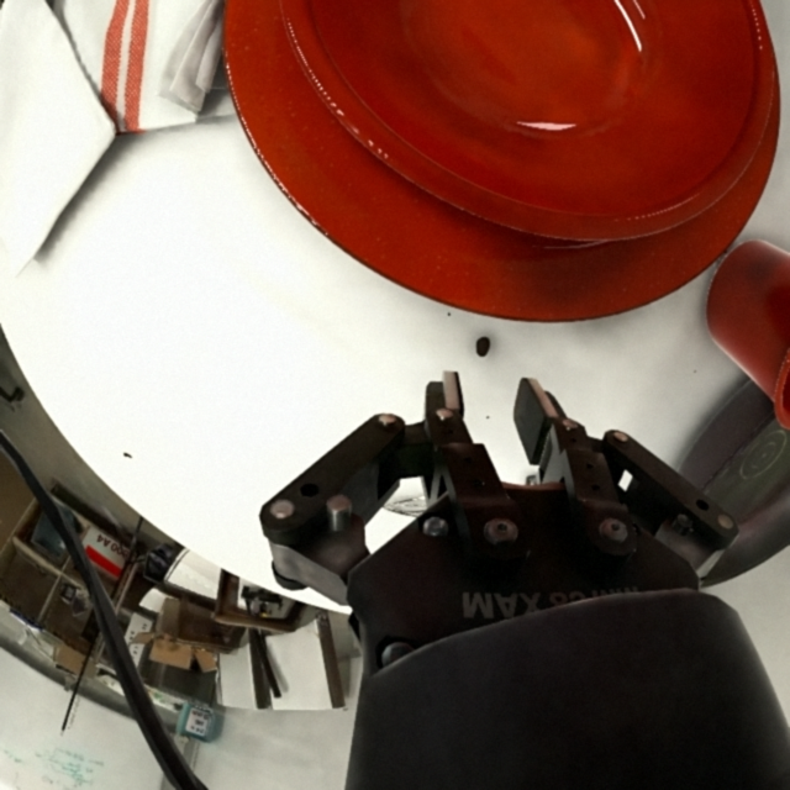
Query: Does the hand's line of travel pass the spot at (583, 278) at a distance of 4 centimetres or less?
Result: Nope
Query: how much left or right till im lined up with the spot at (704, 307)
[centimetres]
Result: Right by 15.1 centimetres
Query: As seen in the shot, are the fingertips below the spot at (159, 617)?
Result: Nope
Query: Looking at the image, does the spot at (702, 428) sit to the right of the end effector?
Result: Yep
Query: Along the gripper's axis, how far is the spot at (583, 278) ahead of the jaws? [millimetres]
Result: 14 millimetres
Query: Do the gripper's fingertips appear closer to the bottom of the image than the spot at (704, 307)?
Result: Yep
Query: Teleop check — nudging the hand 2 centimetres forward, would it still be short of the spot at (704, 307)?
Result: Yep
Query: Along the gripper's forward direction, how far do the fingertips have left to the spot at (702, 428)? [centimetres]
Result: 6.6 centimetres
